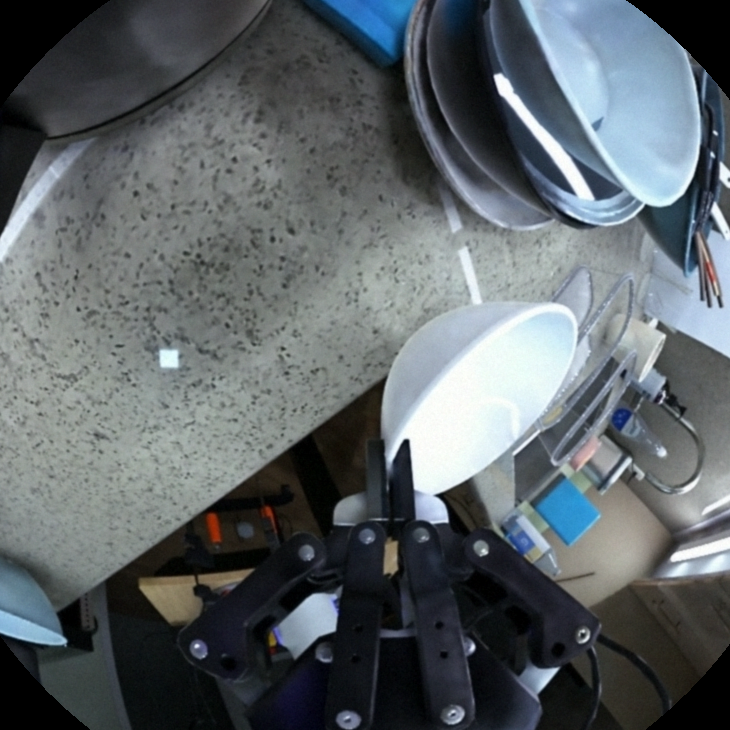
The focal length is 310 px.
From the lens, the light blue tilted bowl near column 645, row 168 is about ninety-five millimetres away.
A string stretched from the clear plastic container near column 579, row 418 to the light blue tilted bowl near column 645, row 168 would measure two hundred ninety-four millimetres.
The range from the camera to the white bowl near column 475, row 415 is one hundred ninety-five millimetres.
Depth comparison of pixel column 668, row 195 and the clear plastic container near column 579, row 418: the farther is the clear plastic container near column 579, row 418.
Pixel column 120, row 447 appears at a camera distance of one hundred sixty-one millimetres.
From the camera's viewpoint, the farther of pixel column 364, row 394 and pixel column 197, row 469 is pixel column 364, row 394.
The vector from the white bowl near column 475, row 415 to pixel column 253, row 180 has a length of one hundred eighty-eight millimetres.
